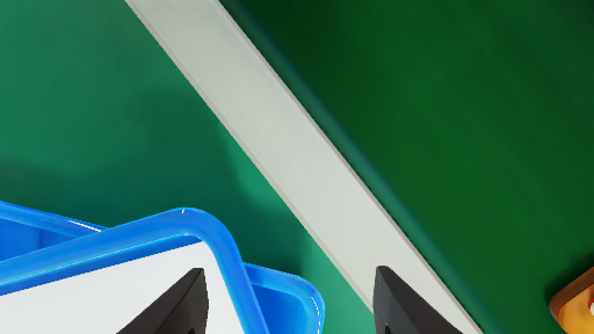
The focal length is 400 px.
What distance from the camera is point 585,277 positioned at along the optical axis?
200 millimetres

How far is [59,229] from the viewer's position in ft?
0.698

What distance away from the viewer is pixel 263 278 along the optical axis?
19.0 centimetres

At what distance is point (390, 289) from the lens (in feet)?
0.296

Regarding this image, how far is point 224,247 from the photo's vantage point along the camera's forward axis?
16.4 cm

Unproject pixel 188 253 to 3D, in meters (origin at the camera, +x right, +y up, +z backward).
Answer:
(-0.052, -0.041, -0.193)

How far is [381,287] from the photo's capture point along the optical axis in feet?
0.327

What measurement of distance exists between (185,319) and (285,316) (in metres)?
0.155

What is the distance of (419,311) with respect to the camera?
0.079 m

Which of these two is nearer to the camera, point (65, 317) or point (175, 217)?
point (175, 217)

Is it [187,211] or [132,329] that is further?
[187,211]

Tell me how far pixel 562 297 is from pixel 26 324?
0.287m

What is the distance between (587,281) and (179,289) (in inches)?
7.89

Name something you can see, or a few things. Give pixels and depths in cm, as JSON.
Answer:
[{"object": "blue tray", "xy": [221, 242], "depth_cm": 16.4}]

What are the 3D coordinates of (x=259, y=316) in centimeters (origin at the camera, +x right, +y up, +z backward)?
(-1.6, -6.2, -16.9)

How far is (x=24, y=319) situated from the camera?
0.227m

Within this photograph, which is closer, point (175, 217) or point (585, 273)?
point (175, 217)

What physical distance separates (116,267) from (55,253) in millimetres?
30
